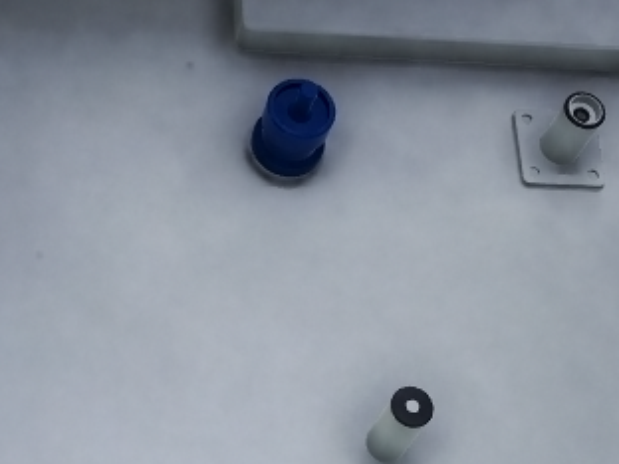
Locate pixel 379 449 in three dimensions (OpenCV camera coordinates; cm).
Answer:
(1.3, 3.9, 31.6)

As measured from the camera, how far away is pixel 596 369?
33.8cm

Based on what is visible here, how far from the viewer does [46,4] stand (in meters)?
0.350

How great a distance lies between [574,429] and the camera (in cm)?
33.2

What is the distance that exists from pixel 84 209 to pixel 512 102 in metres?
0.094

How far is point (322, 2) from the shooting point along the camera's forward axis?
0.354 metres

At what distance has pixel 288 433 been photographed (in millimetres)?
319

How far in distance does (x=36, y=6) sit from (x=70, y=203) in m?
0.045

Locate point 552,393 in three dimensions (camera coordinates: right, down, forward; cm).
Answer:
(4.6, 3.1, 33.4)

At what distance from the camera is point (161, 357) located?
32.0 centimetres

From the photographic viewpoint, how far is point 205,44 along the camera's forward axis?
1.160 feet

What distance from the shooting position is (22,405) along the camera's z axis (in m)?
0.310

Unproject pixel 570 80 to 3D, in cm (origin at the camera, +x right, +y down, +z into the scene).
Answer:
(5.5, -3.2, 36.8)

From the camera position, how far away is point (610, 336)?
0.343 m
